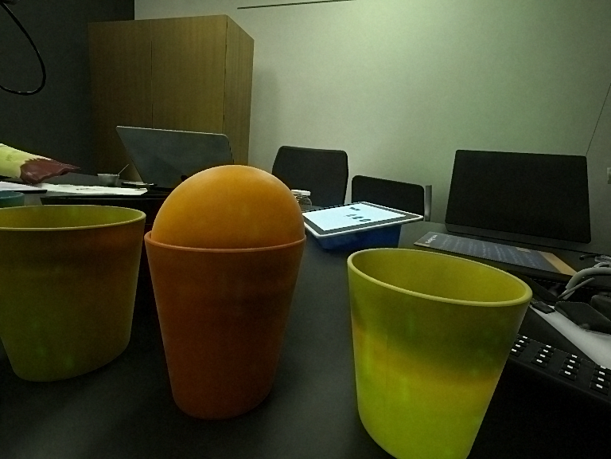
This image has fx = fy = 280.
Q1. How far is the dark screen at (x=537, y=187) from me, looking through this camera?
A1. 0.941 m

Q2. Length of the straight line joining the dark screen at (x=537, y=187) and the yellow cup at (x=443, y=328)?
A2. 1.127 m

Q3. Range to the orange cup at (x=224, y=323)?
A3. 0.118 m

